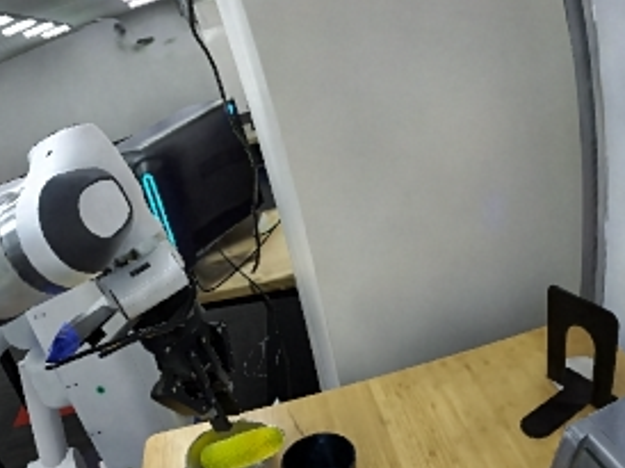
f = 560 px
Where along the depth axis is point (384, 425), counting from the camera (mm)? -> 736 millimeters
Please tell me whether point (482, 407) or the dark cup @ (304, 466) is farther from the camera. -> point (482, 407)
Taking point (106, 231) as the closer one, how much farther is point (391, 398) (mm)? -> 363 millimeters
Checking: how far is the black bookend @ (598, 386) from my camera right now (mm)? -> 654 millimeters
